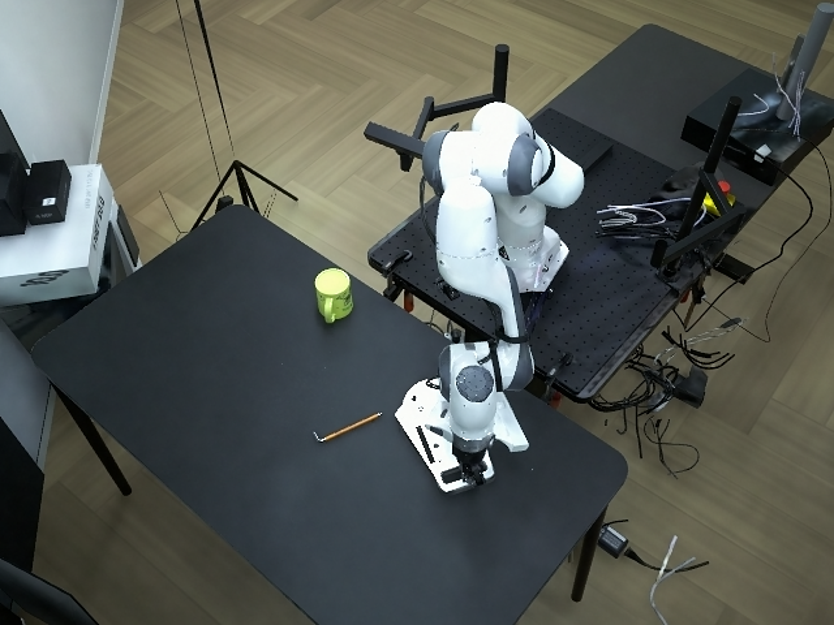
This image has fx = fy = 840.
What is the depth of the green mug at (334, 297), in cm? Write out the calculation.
Actual size ≈ 12.3 cm
Endpoints: (330, 269), (337, 318)
Size in the image = √((337 - 330)² + (318 - 269)²) = 49 px
Distance = focal length × actual size / size in the image = 840 × 12.3 / 49 = 210.9 cm
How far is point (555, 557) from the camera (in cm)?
170.4
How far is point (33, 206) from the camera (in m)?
2.439
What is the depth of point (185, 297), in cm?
214.9
